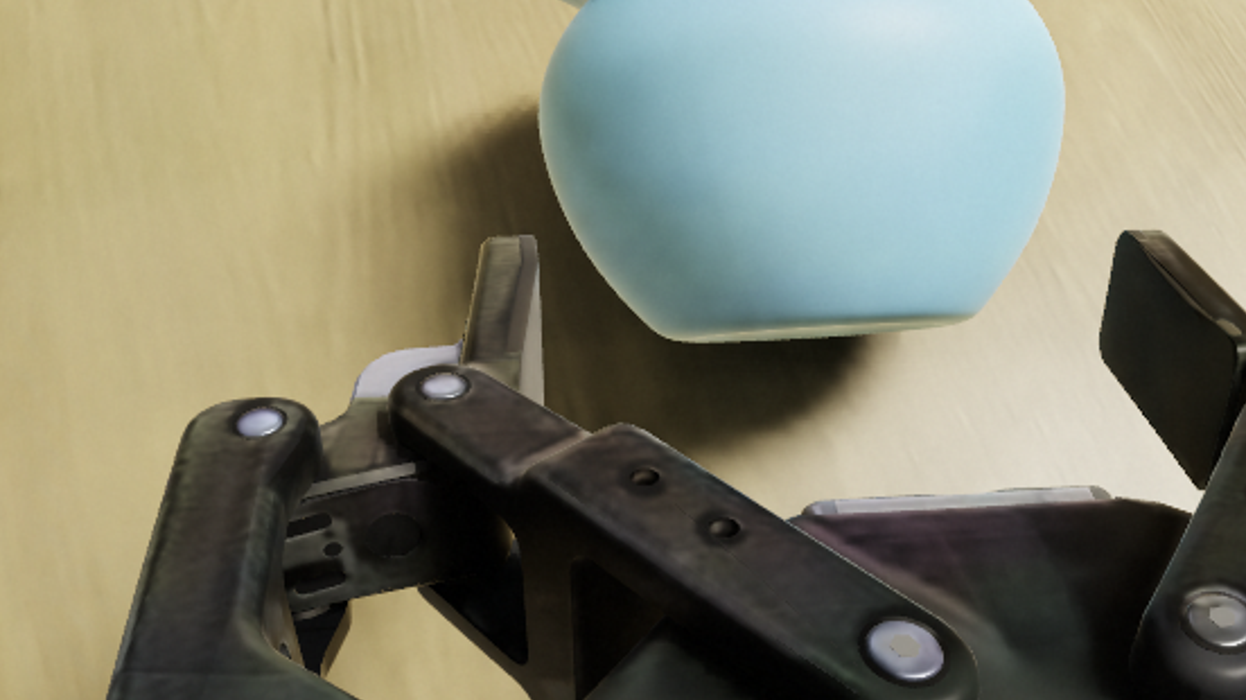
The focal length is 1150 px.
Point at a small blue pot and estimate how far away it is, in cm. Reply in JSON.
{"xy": [813, 145], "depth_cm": 16.7}
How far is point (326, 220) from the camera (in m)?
0.26
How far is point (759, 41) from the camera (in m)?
0.17
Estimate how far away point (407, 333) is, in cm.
25.3
